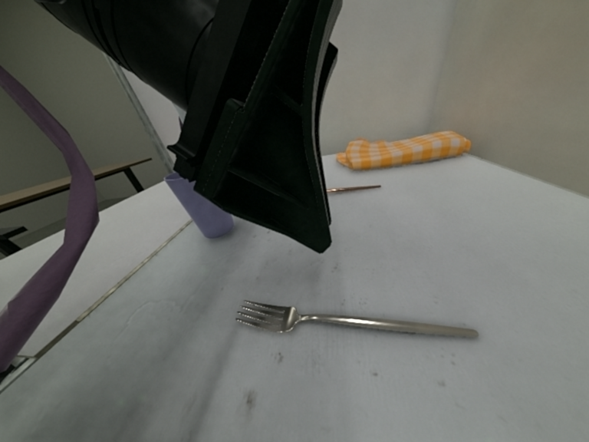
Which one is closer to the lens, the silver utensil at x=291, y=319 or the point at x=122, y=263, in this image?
the silver utensil at x=291, y=319
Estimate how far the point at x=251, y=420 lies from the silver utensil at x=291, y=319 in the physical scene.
~7cm
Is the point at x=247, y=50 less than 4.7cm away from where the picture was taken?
no
